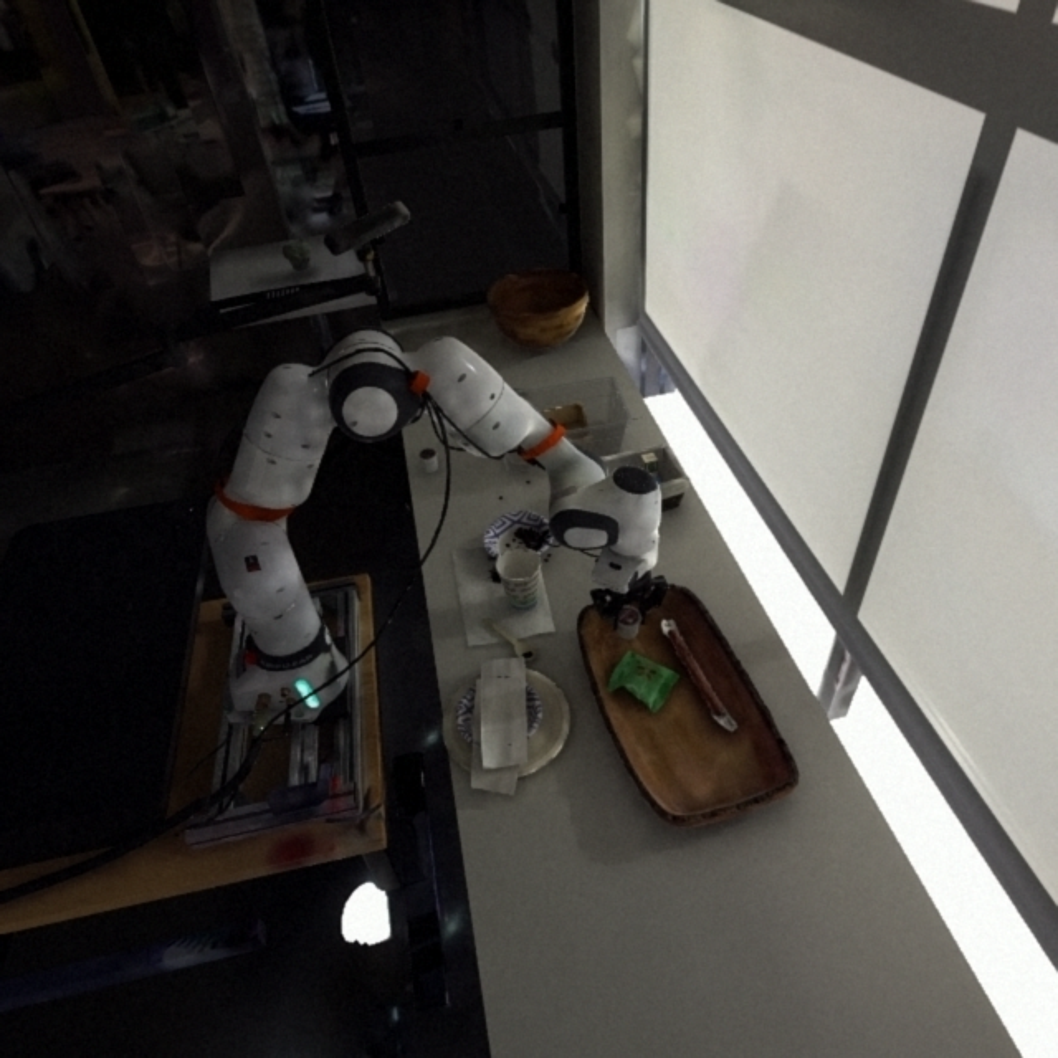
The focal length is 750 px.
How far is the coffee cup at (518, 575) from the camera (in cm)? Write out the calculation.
Actual span ~ 12.8 cm
Edges: (518, 547), (518, 611)
Span in the image = 611 - 547 = 64 px
Distance = focal length * actual span / span in the image = 750 * 12.8 / 64 = 150.0 cm
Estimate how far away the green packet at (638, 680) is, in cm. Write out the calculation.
Actual span ~ 10.4 cm
Edges: (615, 669), (667, 694)
Span in the image = sqrt((667 - 615)**2 + (694 - 669)**2) = 58 px
Distance = focal length * actual span / span in the image = 750 * 10.4 / 58 = 134.5 cm
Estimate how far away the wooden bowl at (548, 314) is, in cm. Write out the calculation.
Actual span ~ 27.4 cm
Edges: (489, 308), (584, 308)
Span in the image = 584 - 489 = 95 px
Distance = focal length * actual span / span in the image = 750 * 27.4 / 95 = 216.3 cm
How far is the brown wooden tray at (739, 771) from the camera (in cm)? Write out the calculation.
Actual span ~ 26.5 cm
Edges: (611, 738), (746, 671)
Span in the image = sqrt((746 - 611)**2 + (738 - 671)**2) = 151 px
Distance = focal length * actual span / span in the image = 750 * 26.5 / 151 = 131.6 cm
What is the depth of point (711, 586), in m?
1.530
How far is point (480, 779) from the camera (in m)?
1.233
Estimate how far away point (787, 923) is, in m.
1.065
